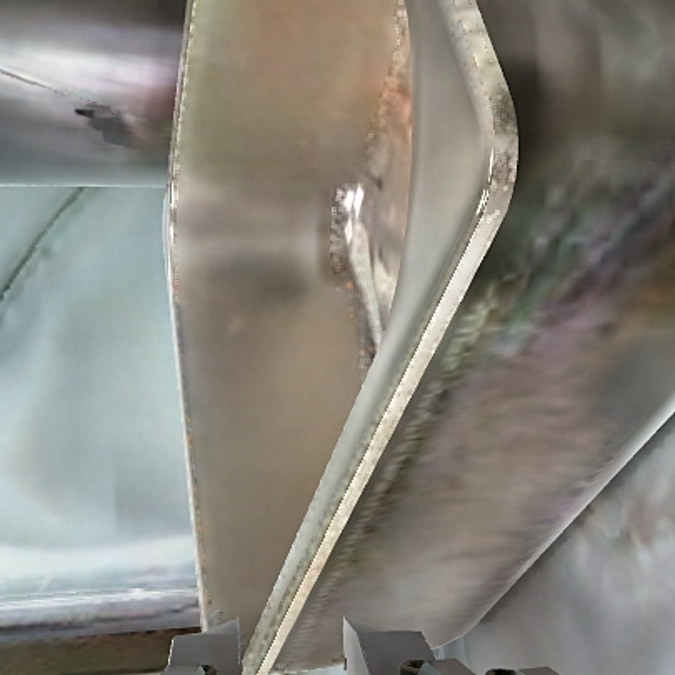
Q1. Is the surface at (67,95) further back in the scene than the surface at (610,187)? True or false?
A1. True.

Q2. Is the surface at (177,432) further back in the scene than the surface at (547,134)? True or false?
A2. True.

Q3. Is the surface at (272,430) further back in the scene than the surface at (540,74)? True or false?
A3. True.

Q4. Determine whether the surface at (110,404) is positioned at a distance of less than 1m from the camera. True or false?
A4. True.

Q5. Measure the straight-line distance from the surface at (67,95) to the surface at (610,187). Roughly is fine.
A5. About 0.43m.

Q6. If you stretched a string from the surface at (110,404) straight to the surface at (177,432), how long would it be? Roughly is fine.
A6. About 0.06m.

